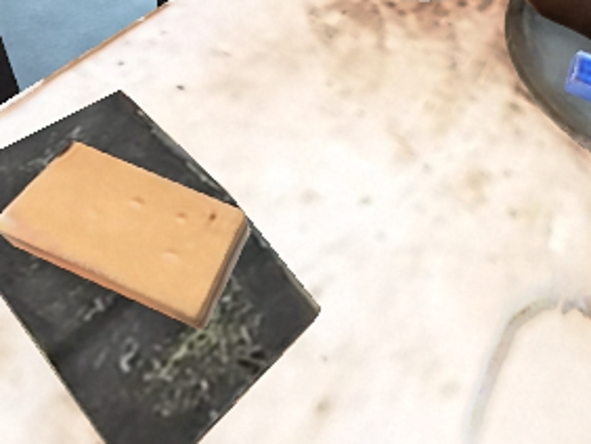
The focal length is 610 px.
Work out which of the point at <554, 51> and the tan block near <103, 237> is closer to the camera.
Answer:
the tan block near <103, 237>
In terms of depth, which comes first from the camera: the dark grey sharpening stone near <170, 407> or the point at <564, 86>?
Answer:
the dark grey sharpening stone near <170, 407>
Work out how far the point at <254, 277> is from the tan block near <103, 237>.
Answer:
about 45 millimeters
